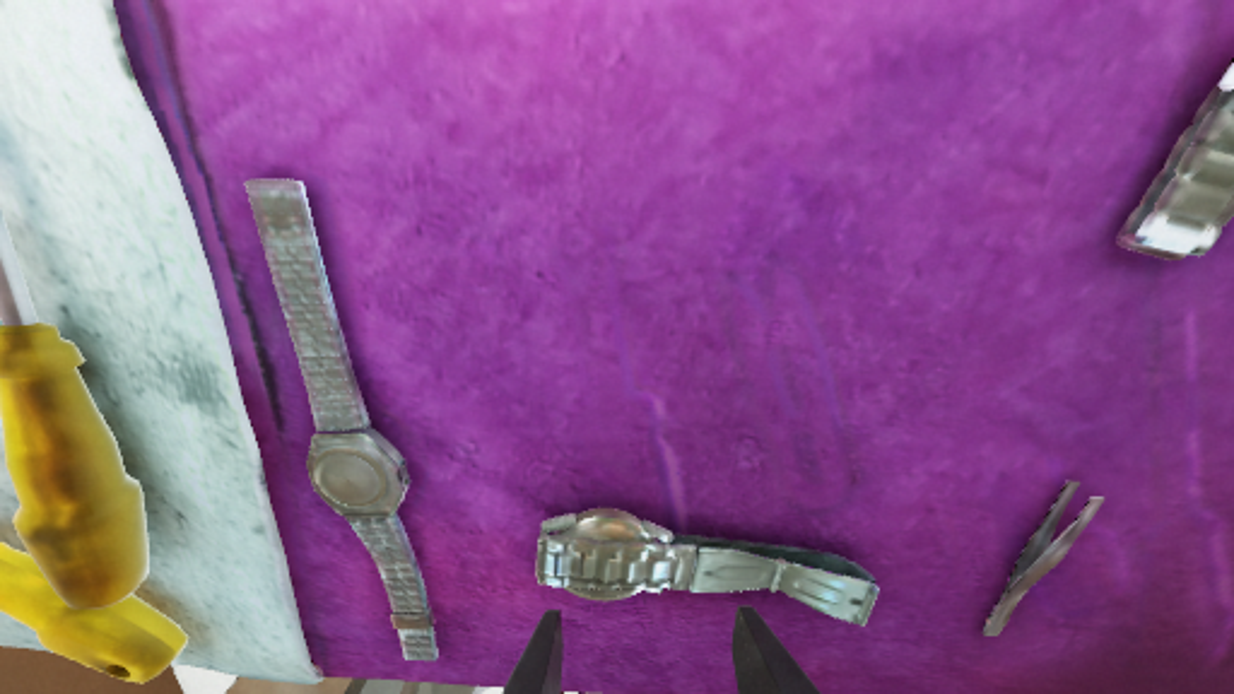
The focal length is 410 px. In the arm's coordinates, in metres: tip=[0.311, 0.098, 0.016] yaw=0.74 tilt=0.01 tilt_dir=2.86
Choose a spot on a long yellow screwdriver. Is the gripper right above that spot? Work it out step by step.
Long yellow screwdriver: pixel (95, 531)
Where the gripper would land: (636, 450)
Error right in the picture: about -0.176 m
Error up in the picture: about -0.014 m
Picture right, in the arm's axes = (cos(yaw), sin(yaw)) = (cos(0.74), sin(0.74)) = (0.738, 0.674)
Picture up, in the arm's axes = (-sin(yaw), cos(yaw)) = (-0.674, 0.738)
Move = error right * picture right + error up * picture up = -0.176 * (0.738, 0.674) + (-0.014) * (-0.674, 0.738) = (-0.120, -0.129) m
Target = tip + move = (0.311, 0.098) + (-0.120, -0.129) = (0.191, -0.031) m
Distance to move = sqrt((-0.120)^2 + (-0.129)^2) = 0.176 m
Lined up (within 0.02 m)? 0.176 >= 0.02, so no
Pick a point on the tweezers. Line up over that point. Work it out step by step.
Tweezers: pixel (1018, 584)
Where the gripper would land: (636, 450)
Error right in the picture: about 0.154 m
Error up in the picture: about -0.060 m
Picture right, in the arm's axes = (cos(yaw), sin(yaw)) = (cos(0.74), sin(0.74)) = (0.738, 0.674)
Picture up, in the arm's axes = (-sin(yaw), cos(yaw)) = (-0.674, 0.738)
Move = error right * picture right + error up * picture up = 0.154 * (0.738, 0.674) + (-0.060) * (-0.674, 0.738) = (0.154, 0.060) m
Target = tip + move = (0.311, 0.098) + (0.154, 0.060) = (0.465, 0.158) m
Distance to move = sqrt(0.154^2 + 0.060^2) = 0.165 m
Already lined up (within 0.02 m)? 0.165 >= 0.02, so no
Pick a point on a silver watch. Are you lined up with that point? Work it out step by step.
Silver watch: pixel (360, 466)
Where the gripper would land: (636, 450)
Error right in the picture: about -0.095 m
Error up in the picture: about 0.000 m
Picture right, in the arm's axes = (cos(yaw), sin(yaw)) = (cos(0.74), sin(0.74)) = (0.738, 0.674)
Picture up, in the arm's axes = (-sin(yaw), cos(yaw)) = (-0.674, 0.738)
Move = error right * picture right + error up * picture up = -0.095 * (0.738, 0.674) + 0.000 * (-0.674, 0.738) = (-0.070, -0.064) m
Target = tip + move = (0.311, 0.098) + (-0.070, -0.064) = (0.241, 0.034) m
Distance to move = sqrt((-0.070)^2 + (-0.064)^2) = 0.095 m
Lined up (within 0.02 m)? 0.095 >= 0.02, so no
